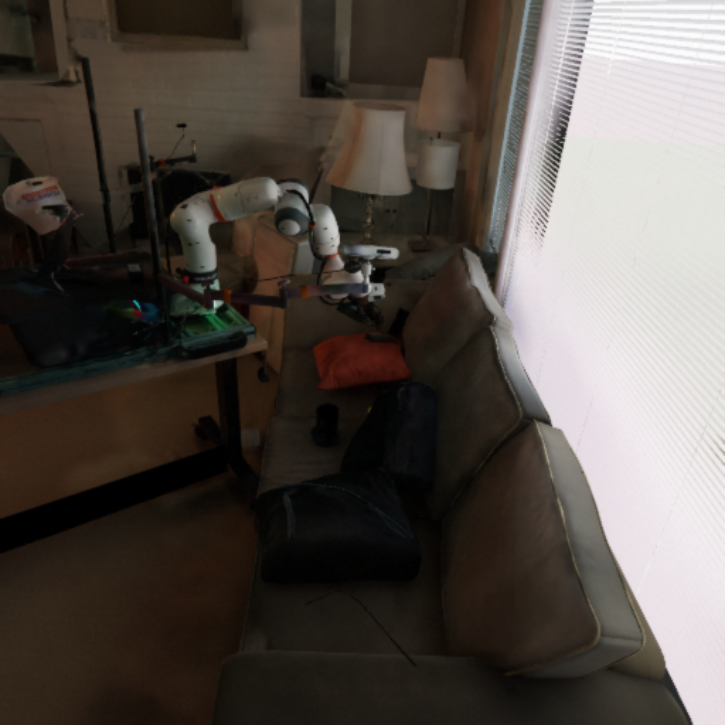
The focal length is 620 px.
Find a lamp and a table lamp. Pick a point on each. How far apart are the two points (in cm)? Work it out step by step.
Lamp: pixel (441, 109), depth ~ 354.2 cm
Table lamp: pixel (363, 157), depth ~ 312.6 cm
Gap across the image ~ 60.2 cm
Depth gap = 354.2 - 312.6 = 41.6 cm
Distance = sqrt(gap across the image**2 + depth gap**2) = sqrt(60.2**2 + 41.6**2) = 73.2 cm
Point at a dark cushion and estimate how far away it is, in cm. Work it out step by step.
Pixel: (299, 548)
Edge pixels: (260, 537), (409, 521)
Size in the image = sqrt((409 - 260)**2 + (537 - 521)**2) = 150 px
Real size ~ 41.5 cm
Depth = focal length * real size / size in the image = 620 * 41.5 / 150 = 171.5 cm
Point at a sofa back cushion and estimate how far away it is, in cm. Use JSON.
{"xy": [487, 390], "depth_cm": 187.6}
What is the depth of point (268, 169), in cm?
387.1
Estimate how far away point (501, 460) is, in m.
1.682
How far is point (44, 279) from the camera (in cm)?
199.0
